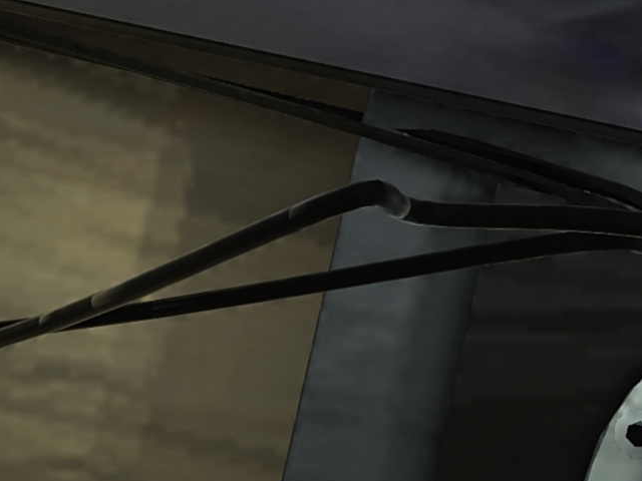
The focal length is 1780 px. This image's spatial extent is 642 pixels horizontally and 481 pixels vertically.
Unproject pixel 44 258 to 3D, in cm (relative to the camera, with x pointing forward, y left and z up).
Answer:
(69.2, 10.8, -0.7)

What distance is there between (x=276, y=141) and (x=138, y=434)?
127 mm

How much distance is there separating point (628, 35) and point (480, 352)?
129 millimetres

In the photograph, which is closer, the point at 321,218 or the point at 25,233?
the point at 321,218

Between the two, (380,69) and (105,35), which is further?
(105,35)

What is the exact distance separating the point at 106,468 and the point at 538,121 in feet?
0.68

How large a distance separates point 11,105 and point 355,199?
0.33 metres

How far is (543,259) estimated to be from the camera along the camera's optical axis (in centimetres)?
62.1

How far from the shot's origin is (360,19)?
0.59m

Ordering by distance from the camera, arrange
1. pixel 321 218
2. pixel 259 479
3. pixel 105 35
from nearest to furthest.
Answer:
pixel 321 218 < pixel 259 479 < pixel 105 35

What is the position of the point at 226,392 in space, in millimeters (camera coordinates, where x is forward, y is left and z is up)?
(675, 36, -58)

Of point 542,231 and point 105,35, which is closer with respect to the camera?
point 542,231

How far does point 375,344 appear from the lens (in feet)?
2.07

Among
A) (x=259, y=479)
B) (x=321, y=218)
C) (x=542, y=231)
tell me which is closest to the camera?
(x=321, y=218)

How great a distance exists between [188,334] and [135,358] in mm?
22

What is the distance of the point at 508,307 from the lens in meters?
0.62

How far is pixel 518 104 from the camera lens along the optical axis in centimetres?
63.2

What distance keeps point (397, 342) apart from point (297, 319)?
0.06 meters

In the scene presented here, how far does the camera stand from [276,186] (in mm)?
696

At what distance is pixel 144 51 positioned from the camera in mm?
713

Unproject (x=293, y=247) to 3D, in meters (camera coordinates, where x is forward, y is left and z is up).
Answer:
(0.689, 0.011, -0.003)

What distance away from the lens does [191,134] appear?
2.306 feet

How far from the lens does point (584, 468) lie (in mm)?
601
